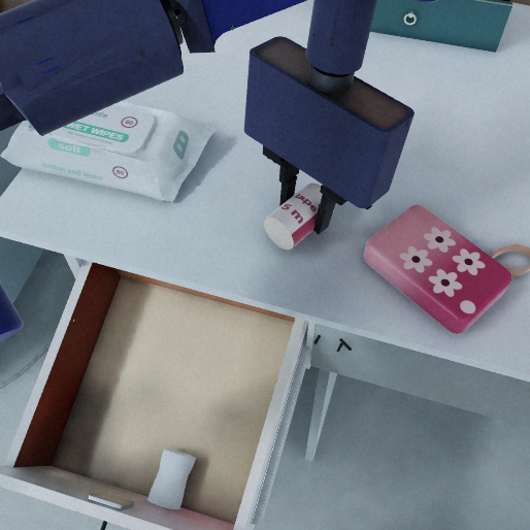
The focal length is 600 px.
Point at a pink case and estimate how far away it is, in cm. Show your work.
Pixel: (463, 277)
Edge pixels: (400, 215), (499, 297)
Size in the image = sqrt((499 - 400)**2 + (297 - 215)**2) = 129 px
Real size ~ 12.9 cm
Distance = focal length * real size / size in the image = 600 * 12.9 / 129 = 60.0 cm
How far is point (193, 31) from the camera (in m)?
0.352
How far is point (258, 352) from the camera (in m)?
0.841
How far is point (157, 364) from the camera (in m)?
0.845
